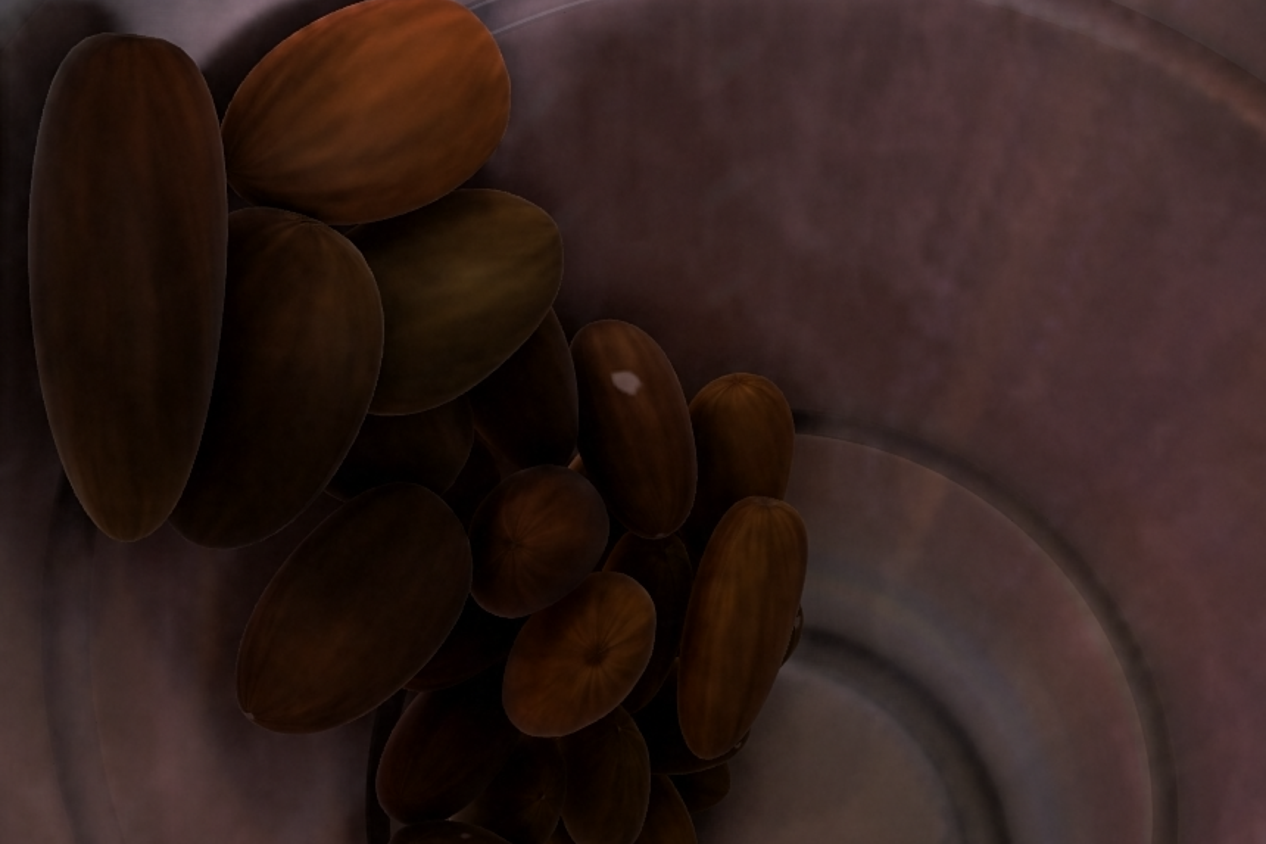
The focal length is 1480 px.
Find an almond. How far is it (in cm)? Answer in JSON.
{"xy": [654, 498], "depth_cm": 11.6}
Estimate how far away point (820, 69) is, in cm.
11.0
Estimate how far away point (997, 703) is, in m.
0.17
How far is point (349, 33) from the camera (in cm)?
8.3
